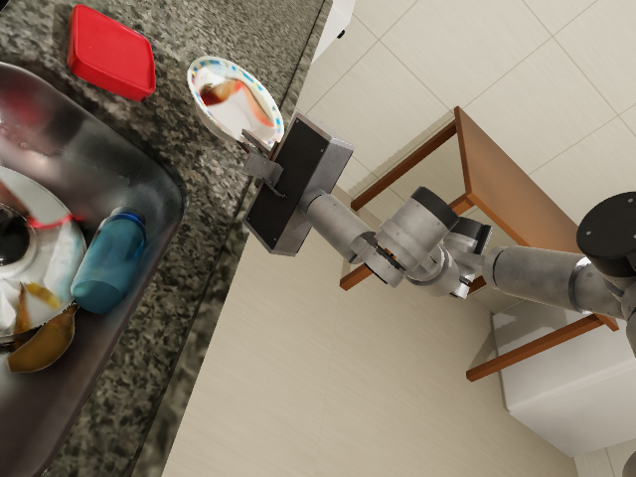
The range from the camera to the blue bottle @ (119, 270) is 61.5 centimeters.
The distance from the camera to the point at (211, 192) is 72.9 centimeters.
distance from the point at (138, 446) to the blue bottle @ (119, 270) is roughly 22.0 centimeters
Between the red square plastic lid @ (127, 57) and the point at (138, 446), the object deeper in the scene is the red square plastic lid @ (127, 57).
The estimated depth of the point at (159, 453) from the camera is 47.4 centimeters.
